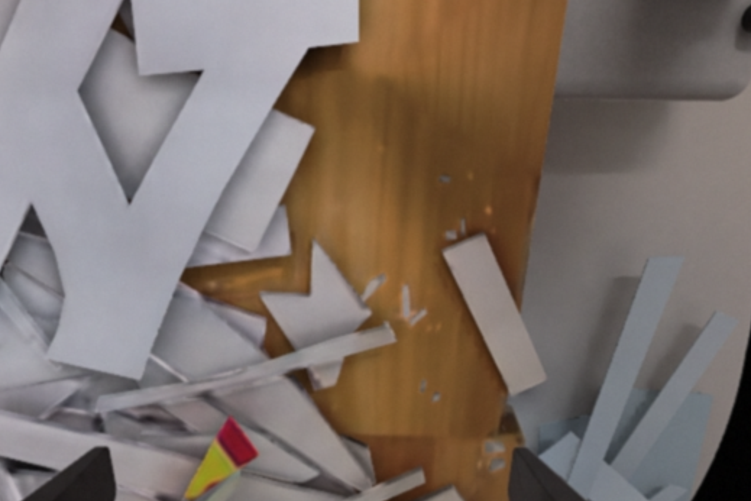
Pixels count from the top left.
Question: Can you estimate how wide the wide white foam strip at <507, 336> actually is in m? Format: JSON
Answer: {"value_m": 0.020}

Question: Work out which of the wide white foam strip at <507, 336> and the white foam board character at <2, 168> is closer to the camera. Format: JSON
Answer: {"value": "white foam board character"}

Question: what depth is the snack bag at <233, 445> at
I need it in m. Format: JSON
Answer: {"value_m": 0.252}

